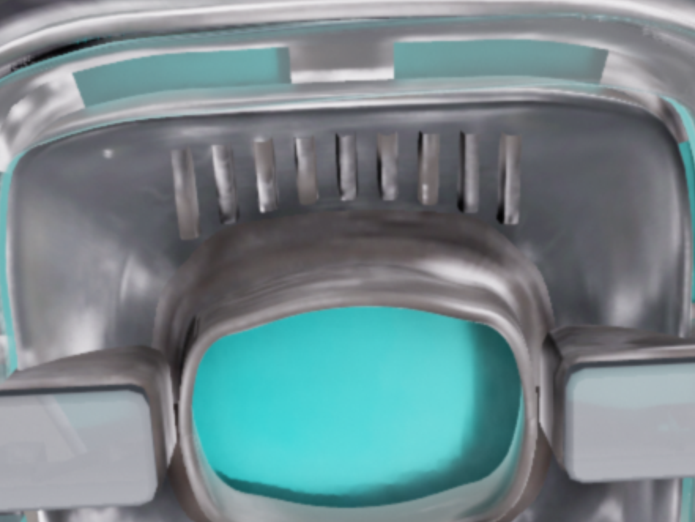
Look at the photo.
camera range to point [431, 309] (inches): 6
point [431, 309] to point [85, 182] dist (inches): 2
point [639, 254] distance from viewpoint (inches): 7
camera-to-point [98, 327] distance (inches): 7
